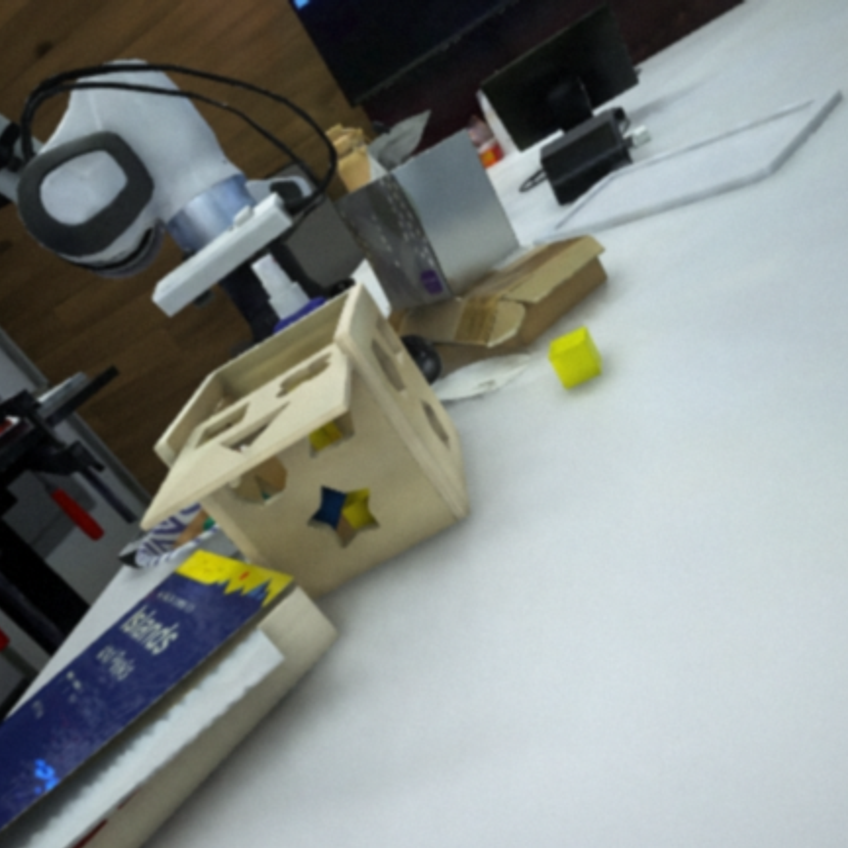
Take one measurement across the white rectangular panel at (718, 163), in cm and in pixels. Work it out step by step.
True size ≈ 33.6 cm
Edges: (544, 230), (822, 124)
Size in pixels = √((822 − 544)² + (230 − 124)²) = 298 px
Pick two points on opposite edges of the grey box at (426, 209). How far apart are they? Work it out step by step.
True size ≈ 15.0 cm
Edges: (360, 246), (487, 175)
Size in pixels = √((487 − 360)² + (246 − 175)²) = 145 px
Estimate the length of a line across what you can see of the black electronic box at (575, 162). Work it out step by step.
True size ≈ 11.5 cm
Edges: (548, 179), (622, 135)
Size in pixels = √((622 − 548)² + (179 − 135)²) = 86 px
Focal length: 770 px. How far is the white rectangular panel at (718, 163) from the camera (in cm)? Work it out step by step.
Depth = focal length × true size ÷ size in pixels = 770 × 33.6 ÷ 298 = 86.8 cm
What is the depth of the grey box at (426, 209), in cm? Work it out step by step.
Depth = focal length × true size ÷ size in pixels = 770 × 15.0 ÷ 145 = 79.7 cm
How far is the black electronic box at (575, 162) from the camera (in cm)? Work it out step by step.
Depth = focal length × true size ÷ size in pixels = 770 × 11.5 ÷ 86 = 103.0 cm
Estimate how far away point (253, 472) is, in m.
0.55
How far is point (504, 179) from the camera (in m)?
1.64
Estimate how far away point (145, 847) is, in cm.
39.3
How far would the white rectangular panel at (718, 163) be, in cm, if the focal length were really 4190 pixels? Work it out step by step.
Depth = focal length × true size ÷ size in pixels = 4190 × 33.6 ÷ 298 = 472.4 cm
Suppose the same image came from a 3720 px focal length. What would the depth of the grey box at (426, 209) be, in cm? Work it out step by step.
Depth = focal length × true size ÷ size in pixels = 3720 × 15.0 ÷ 145 = 384.8 cm
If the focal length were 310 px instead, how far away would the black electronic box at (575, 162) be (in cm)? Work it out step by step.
Depth = focal length × true size ÷ size in pixels = 310 × 11.5 ÷ 86 = 41.5 cm
